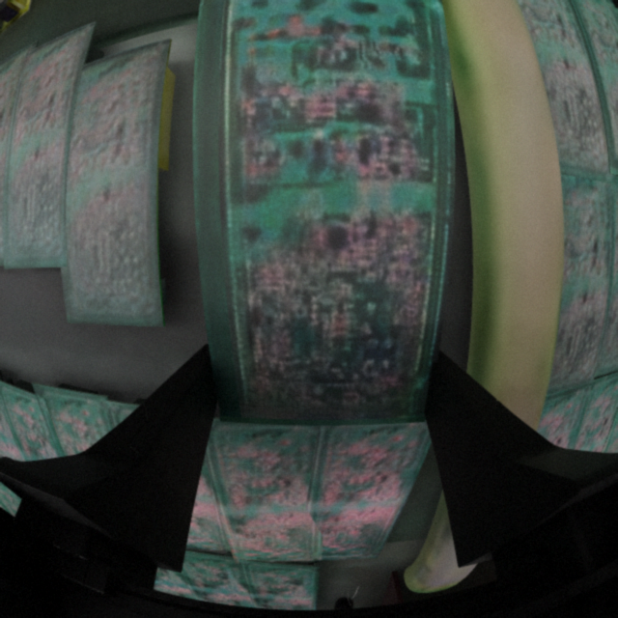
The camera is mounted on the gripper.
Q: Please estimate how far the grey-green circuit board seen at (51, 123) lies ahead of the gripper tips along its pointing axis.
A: About 72 millimeters.
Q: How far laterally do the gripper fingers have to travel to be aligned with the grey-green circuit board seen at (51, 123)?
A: From here, 144 millimeters left.
